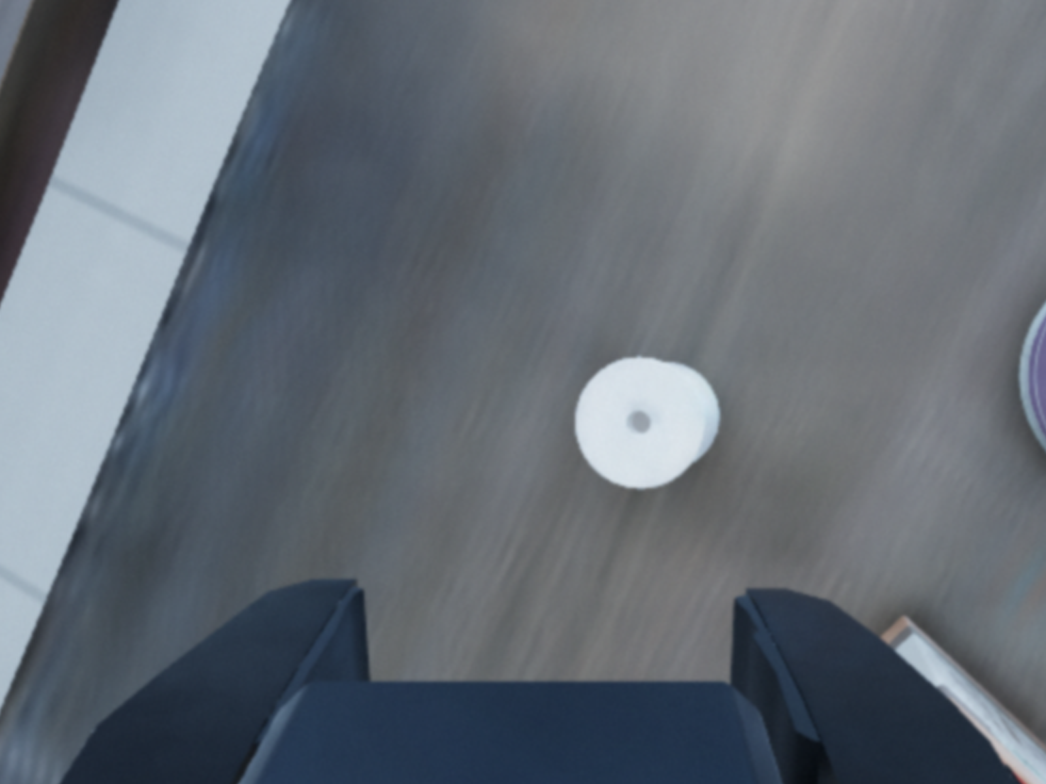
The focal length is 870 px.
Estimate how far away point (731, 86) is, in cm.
23.9
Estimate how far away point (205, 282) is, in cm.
27.3
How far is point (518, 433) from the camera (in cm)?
25.0
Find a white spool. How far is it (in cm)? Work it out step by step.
Pixel: (659, 418)
Opposite edges: (598, 372), (690, 464)
Span in pixels = √((690 − 598)² + (464 − 372)²) = 130 px
True span ≈ 2.9 cm
Depth = focal length × true span / span in pixels = 870 × 2.9 / 130 = 19.4 cm
